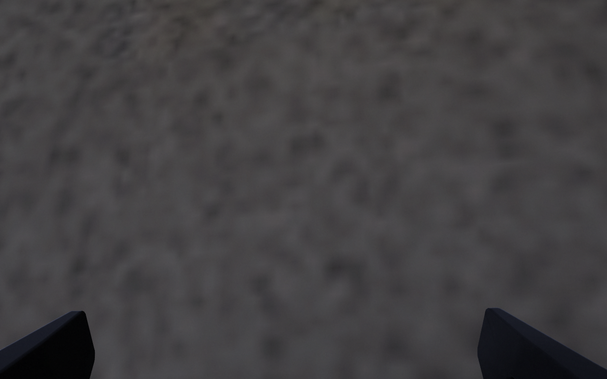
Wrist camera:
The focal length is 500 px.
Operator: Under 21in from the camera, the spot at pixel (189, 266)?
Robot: Yes.
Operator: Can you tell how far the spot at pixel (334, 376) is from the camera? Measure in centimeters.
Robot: It's about 21.3cm away.
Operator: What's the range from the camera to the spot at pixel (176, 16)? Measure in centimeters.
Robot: The spot at pixel (176, 16) sits about 30.6cm away.
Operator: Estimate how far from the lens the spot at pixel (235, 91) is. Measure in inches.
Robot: 10.9in or so.
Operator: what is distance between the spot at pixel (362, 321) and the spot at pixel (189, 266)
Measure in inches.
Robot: About 3.5in, straight-line.
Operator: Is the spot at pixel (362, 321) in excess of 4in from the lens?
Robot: Yes.
